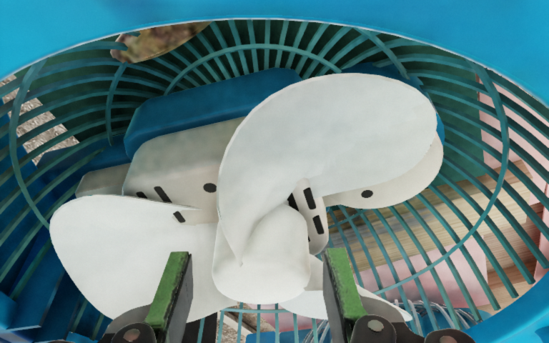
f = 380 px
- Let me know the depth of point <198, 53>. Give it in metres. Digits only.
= 0.181
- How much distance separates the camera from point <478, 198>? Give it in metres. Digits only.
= 0.253
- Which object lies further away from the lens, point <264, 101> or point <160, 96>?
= point <160, 96>
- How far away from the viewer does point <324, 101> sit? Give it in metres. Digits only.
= 0.111
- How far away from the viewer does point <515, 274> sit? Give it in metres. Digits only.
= 0.380
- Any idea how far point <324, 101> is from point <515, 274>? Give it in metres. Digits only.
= 0.371
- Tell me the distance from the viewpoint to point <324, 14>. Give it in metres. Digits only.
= 0.068
